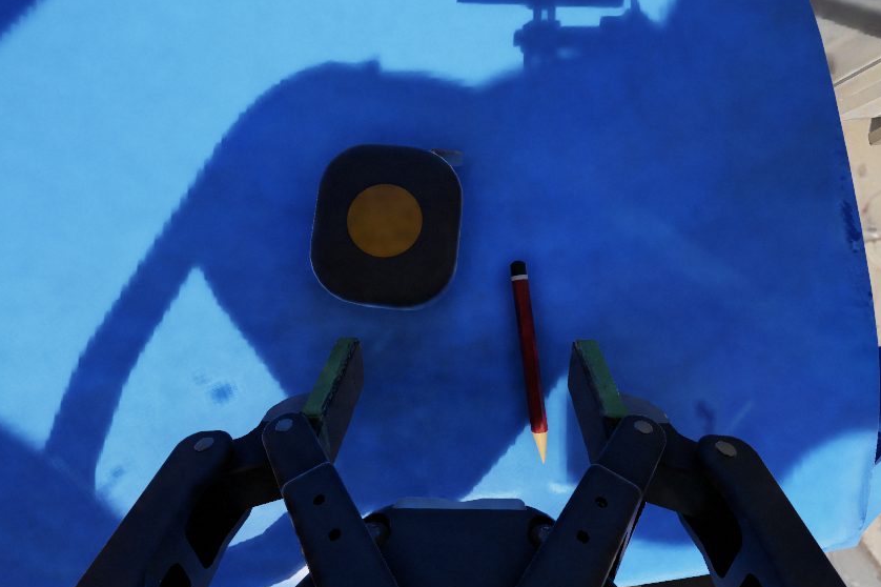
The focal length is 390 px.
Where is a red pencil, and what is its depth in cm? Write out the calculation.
Position in the image: (525, 303)
Opposite edges: (517, 261), (543, 462)
Size in pixels = sqrt((543 - 517)^2 + (462 - 261)^2) = 203 px
Physical size ≈ 9.1 cm
Depth = focal length * physical size / size in pixels = 390 * 9.1 / 203 = 17.5 cm
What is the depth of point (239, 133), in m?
0.188
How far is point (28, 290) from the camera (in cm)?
16.7
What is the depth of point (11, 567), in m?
0.165
